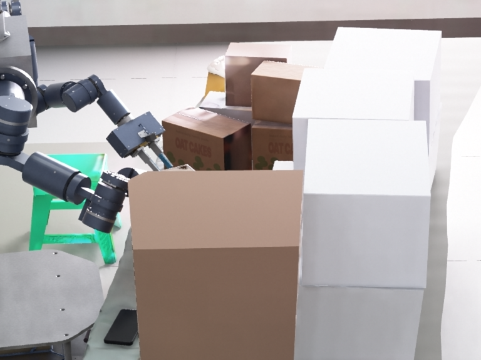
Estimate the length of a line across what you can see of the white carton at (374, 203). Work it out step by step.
Physical size ≈ 30.1 cm
Opposite edges: (303, 202), (430, 204)
Size in pixels = √((430 - 303)² + (204 - 202)²) = 127 px
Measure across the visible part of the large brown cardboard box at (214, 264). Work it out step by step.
Physical size ≈ 36.6 cm
Opposite edges: (133, 264), (299, 264)
Size in pixels = 299 - 133 = 166 px
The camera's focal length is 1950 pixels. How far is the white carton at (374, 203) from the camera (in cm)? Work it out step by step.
Depth = focal length · physical size / size in pixels = 1950 · 30.1 / 127 = 462.2 cm
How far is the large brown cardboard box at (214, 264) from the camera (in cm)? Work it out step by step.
Depth = focal length · physical size / size in pixels = 1950 · 36.6 / 166 = 429.9 cm
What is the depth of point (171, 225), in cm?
440.4
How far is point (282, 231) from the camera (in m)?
4.360
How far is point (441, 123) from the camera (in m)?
6.133
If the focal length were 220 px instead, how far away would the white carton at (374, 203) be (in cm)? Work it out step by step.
Depth = focal length · physical size / size in pixels = 220 · 30.1 / 127 = 52.1 cm
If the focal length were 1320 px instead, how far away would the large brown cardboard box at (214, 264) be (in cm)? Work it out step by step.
Depth = focal length · physical size / size in pixels = 1320 · 36.6 / 166 = 291.0 cm
